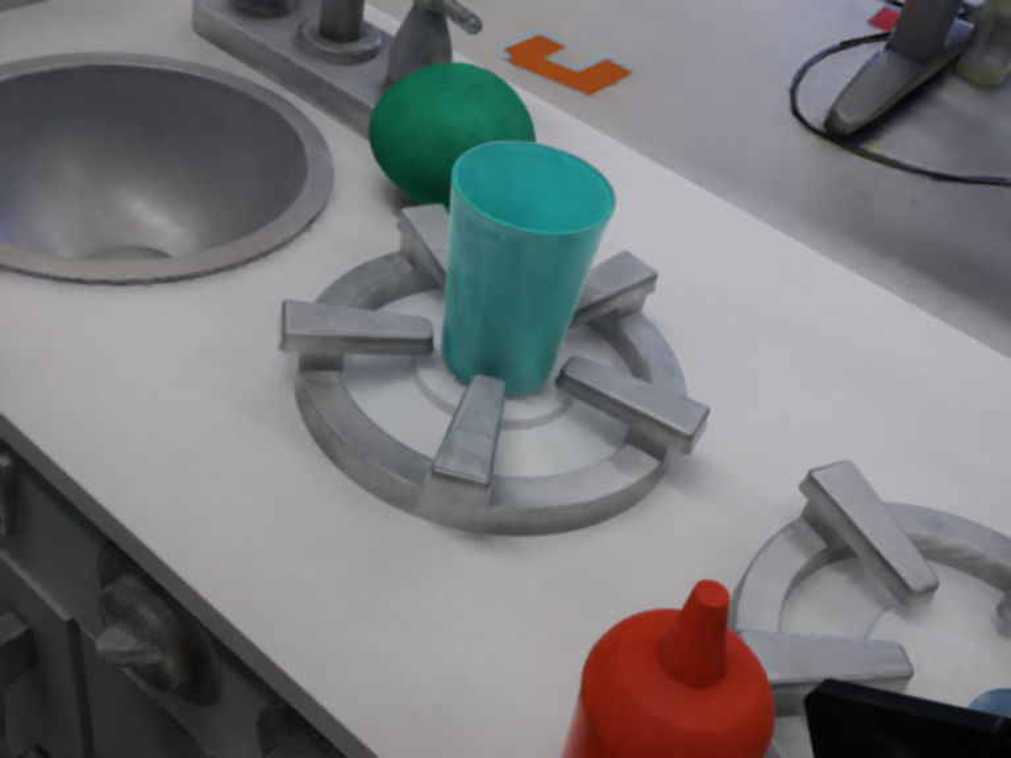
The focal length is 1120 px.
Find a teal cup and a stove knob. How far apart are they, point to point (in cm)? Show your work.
Teal cup: pixel (532, 291), depth: about 32.5 cm
Stove knob: pixel (133, 628), depth: about 33.0 cm
Difference in the image plane: about 15.3 cm
Depth difference = 33.0 - 32.5 = 0.5 cm
Distance = sqrt(difference in the image plane^2 + depth difference^2) = sqrt(15.3^2 + 0.5^2) = 15.3 cm
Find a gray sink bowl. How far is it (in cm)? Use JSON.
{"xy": [155, 176], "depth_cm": 50.9}
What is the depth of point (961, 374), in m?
0.43
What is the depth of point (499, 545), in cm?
32.9
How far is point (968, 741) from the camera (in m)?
0.20
